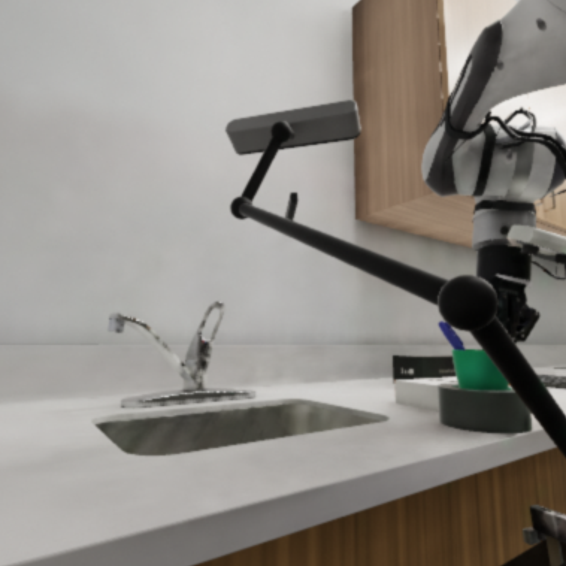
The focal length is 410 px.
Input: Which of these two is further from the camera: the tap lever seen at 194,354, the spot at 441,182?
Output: the tap lever seen at 194,354
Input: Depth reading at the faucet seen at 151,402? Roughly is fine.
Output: ~70 centimeters
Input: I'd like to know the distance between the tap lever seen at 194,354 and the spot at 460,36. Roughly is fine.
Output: ~110 centimeters
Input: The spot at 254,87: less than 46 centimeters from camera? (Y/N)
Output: N
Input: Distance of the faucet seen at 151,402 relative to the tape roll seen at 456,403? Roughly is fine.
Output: ~48 centimeters
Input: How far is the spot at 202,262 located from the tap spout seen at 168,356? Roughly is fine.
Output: ~32 centimeters
